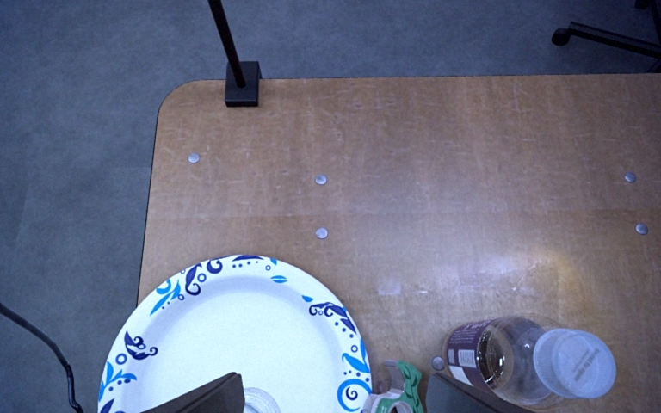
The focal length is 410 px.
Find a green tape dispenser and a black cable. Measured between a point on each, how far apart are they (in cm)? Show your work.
Green tape dispenser: pixel (398, 384), depth: about 40.3 cm
Black cable: pixel (63, 360), depth: about 24.5 cm
Gap in the image plane: about 24.0 cm
Depth gap = 40.3 - 24.5 = 15.8 cm
Straight-line distance = sqrt(gap in the image plane^2 + depth gap^2) = sqrt(24.0^2 + 15.8^2) = 28.7 cm
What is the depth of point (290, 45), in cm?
143.8
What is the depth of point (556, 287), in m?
0.442
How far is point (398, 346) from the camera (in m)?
0.422
